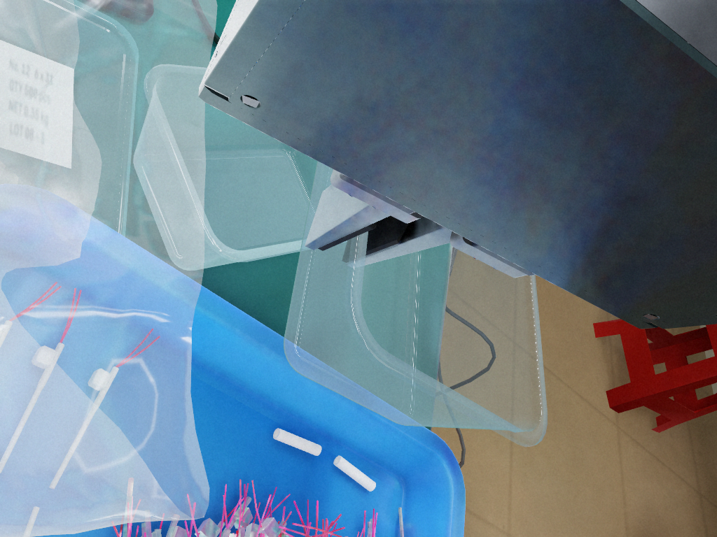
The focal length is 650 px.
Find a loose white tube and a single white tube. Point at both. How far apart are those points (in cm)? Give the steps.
Loose white tube: at (310, 446), depth ≈ 37.5 cm
Single white tube: at (347, 465), depth ≈ 38.8 cm
Gap in the image plane ≈ 2.6 cm
Depth gap = 38.8 - 37.5 = 1.3 cm
Distance = √(gap in the image plane² + depth gap²) = √(2.6² + 1.3²) = 2.9 cm
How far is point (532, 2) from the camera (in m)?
0.093
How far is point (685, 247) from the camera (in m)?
0.146
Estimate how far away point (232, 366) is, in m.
0.356
